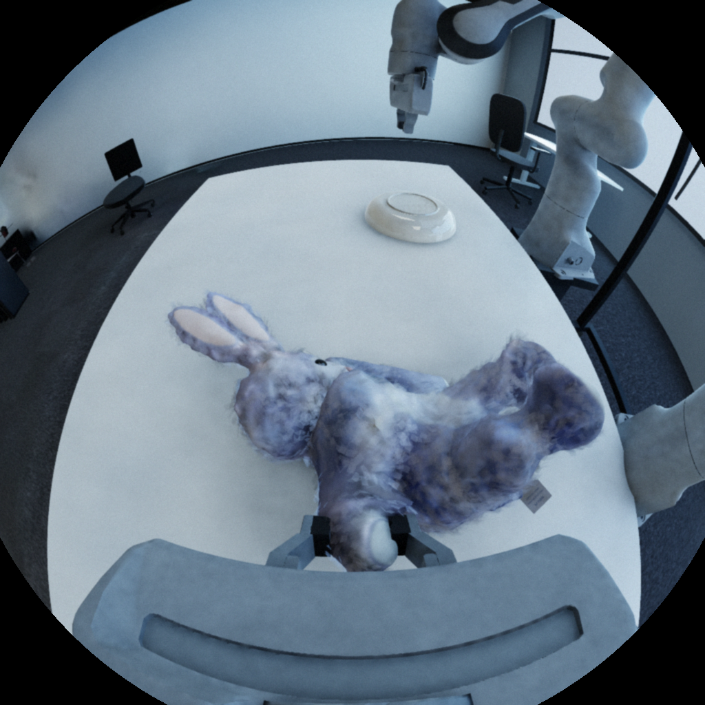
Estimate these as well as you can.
The vector from the purple rabbit doll seen at <291, 402> to the white plate seen at <381, 215> has a length of 0.389 m.
The depth of the white plate seen at <381, 215> is 0.438 m.
Given the purple rabbit doll seen at <291, 402> and the spot at pixel <366, 328>, the farther one from the lens is the spot at pixel <366, 328>.
